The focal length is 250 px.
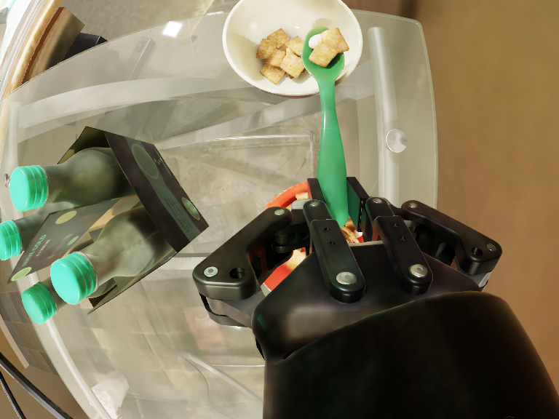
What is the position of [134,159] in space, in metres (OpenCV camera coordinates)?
(-0.118, -0.041, 0.177)

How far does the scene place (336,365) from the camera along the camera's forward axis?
1.43 inches

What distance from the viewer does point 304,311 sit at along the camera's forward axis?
0.070m

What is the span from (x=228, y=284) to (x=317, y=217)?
2.06 inches

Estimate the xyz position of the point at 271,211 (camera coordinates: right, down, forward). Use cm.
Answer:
(-0.4, 0.1, 12.3)

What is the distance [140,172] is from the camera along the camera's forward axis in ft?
0.577

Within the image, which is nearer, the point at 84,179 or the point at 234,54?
the point at 84,179

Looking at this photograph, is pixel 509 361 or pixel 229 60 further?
pixel 229 60

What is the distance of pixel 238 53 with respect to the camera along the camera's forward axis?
0.193m

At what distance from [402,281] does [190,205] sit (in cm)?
21.4

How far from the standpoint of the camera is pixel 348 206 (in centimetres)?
16.1

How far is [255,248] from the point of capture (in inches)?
4.02

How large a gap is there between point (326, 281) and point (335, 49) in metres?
0.166

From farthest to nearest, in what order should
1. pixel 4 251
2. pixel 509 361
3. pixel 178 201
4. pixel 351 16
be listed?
pixel 178 201 > pixel 351 16 > pixel 4 251 > pixel 509 361

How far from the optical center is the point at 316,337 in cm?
6.2

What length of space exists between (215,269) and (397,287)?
0.209 feet

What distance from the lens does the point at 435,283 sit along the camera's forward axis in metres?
0.073
